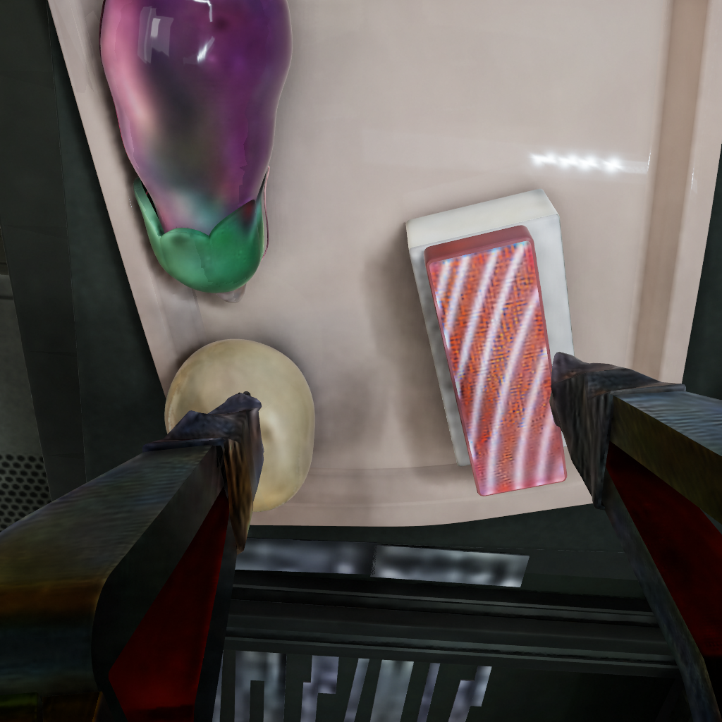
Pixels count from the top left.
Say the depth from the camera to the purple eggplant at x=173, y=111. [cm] 14.9
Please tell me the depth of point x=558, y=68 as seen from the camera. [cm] 17.6
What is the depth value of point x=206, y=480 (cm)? 11.3
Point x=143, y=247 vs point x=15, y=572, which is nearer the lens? point x=15, y=572
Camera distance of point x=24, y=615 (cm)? 7.2
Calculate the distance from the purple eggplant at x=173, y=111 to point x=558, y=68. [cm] 9.2
